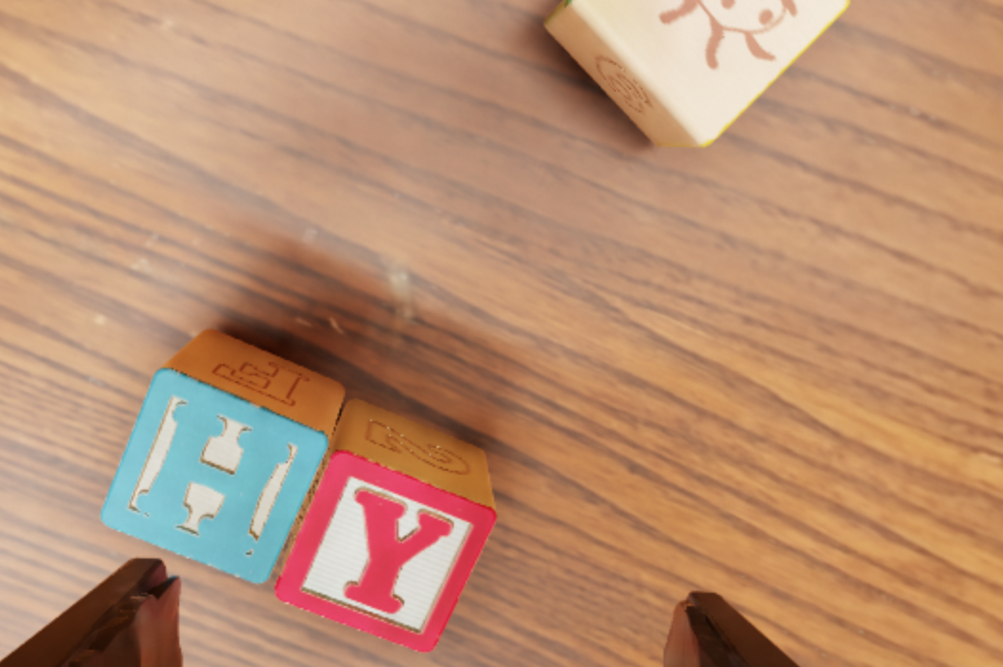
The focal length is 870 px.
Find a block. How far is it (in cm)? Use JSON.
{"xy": [731, 23], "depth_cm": 12.8}
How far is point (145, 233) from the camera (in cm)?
16.3
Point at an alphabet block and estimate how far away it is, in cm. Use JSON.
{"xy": [403, 483], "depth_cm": 14.4}
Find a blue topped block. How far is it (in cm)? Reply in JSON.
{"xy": [250, 427], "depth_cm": 14.0}
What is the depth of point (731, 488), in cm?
17.9
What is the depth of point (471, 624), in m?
0.185
